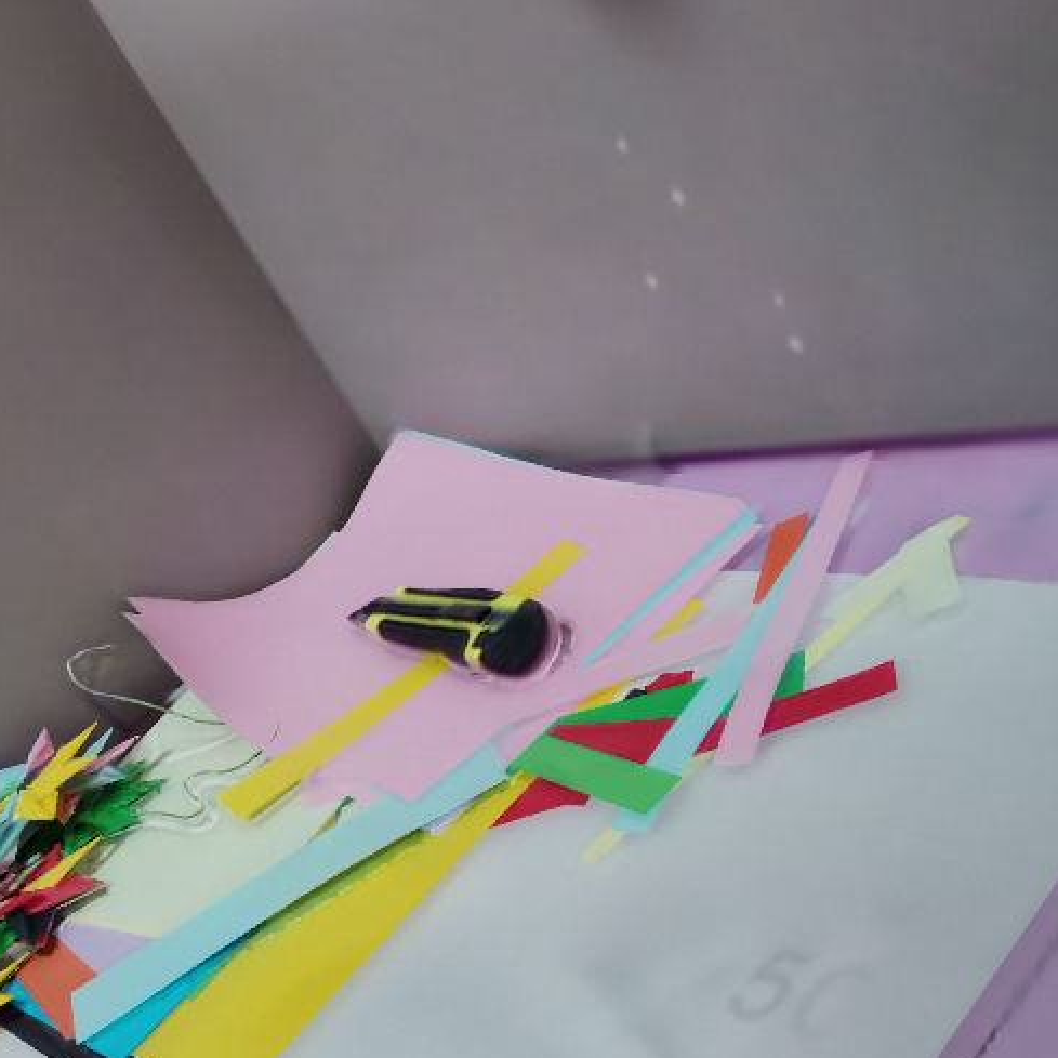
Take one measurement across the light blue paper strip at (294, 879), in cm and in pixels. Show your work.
Physical size ≈ 21.2 cm
Endpoints: (73, 1017), (497, 755)
Size in pixels = √((497 - 73)² + (1017 - 755)²) = 498 px
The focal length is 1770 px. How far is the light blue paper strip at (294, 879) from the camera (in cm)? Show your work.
Distance = focal length · physical size / size in pixels = 1770 · 21.2 / 498 = 75.3 cm
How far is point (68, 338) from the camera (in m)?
0.950
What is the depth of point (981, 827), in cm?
56.4
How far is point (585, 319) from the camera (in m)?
0.859
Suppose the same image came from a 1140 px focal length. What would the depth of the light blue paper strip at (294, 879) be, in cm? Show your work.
Distance = focal length · physical size / size in pixels = 1140 · 21.2 / 498 = 48.5 cm
